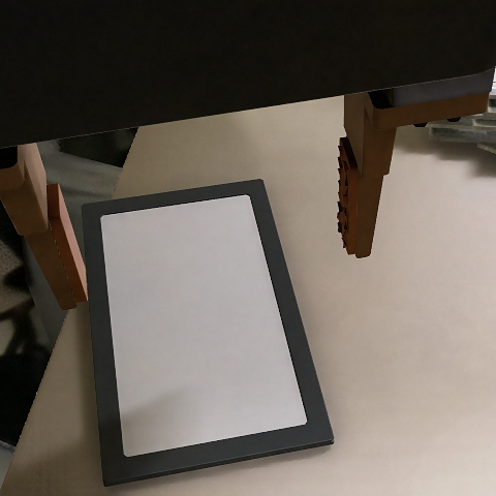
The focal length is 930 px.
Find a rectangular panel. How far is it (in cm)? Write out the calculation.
Pixel: (213, 297)
Opposite edges: (92, 346), (298, 307)
Span in the image = sqrt((298 - 92)**2 + (346 - 307)**2) = 210 px
Real span ~ 6.7 cm
Distance = focal length * real span / span in the image = 930 * 6.7 / 210 = 29.7 cm
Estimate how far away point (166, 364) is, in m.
0.289
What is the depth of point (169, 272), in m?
0.315
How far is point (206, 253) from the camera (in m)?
0.321
